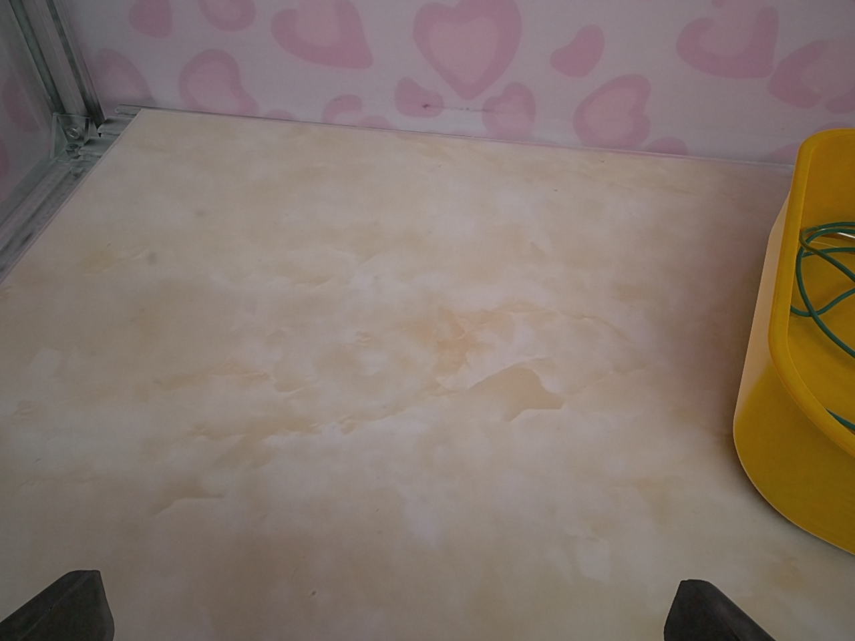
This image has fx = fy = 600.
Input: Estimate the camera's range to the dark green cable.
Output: The distance from the camera to the dark green cable is 0.313 m.
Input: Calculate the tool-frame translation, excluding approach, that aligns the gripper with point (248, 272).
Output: In the gripper's frame, pointing the fingers straight at point (248, 272) calls for a shift of 0.088 m left and 0.044 m down.
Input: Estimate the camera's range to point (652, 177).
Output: The distance from the camera to point (652, 177) is 0.411 m.
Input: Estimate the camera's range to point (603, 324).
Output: The distance from the camera to point (603, 324) is 0.313 m.
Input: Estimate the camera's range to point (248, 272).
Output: The distance from the camera to point (248, 272) is 0.324 m.
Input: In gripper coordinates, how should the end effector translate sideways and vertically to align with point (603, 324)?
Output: To line the gripper up with point (603, 324) in its own frame, it should move 0.099 m right and 0.063 m down.
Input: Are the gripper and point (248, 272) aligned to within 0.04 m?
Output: No.
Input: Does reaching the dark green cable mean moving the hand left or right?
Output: Horizontally, the dark green cable is offset from the gripper to the right.
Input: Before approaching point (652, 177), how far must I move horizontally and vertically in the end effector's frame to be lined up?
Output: The in-plane displacement from the gripper axis to point (652, 177) amounts to 0.162 m right and 0.022 m down.
